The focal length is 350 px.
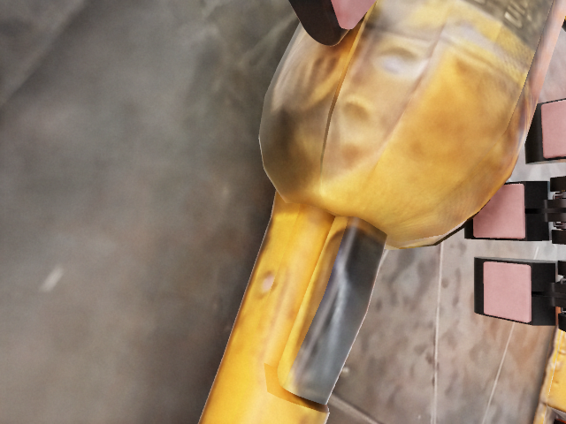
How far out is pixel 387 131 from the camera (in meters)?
0.107

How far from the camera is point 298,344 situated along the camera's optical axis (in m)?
0.120

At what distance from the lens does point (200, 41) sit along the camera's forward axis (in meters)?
0.162

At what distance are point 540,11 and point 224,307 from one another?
164mm

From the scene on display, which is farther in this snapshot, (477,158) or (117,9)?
(117,9)

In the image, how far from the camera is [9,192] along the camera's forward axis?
0.125m

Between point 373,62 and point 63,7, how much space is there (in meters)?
0.118

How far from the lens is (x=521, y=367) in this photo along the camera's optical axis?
0.989 feet

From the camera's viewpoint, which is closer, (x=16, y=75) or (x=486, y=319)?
(x=16, y=75)

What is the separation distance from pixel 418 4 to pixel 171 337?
0.511ft

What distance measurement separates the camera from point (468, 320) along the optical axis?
0.264 meters

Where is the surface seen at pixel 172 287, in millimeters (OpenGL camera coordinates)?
(-48, -33, -154)

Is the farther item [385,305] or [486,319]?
[486,319]

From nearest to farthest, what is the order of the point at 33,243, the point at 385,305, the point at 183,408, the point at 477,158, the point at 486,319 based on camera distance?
the point at 477,158
the point at 33,243
the point at 183,408
the point at 385,305
the point at 486,319

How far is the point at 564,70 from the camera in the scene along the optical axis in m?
0.354

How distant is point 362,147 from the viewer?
4.38 inches

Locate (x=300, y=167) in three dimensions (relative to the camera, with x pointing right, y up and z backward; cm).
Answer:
(0.6, 1.6, -12.4)

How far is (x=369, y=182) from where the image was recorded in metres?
0.113

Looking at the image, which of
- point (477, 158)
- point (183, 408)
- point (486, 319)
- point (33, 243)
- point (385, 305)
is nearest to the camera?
point (477, 158)

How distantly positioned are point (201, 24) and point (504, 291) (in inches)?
7.06

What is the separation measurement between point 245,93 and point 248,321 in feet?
0.350

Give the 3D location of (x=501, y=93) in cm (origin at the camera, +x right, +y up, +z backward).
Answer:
(6.6, 3.6, -10.7)

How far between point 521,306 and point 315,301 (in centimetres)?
9.1
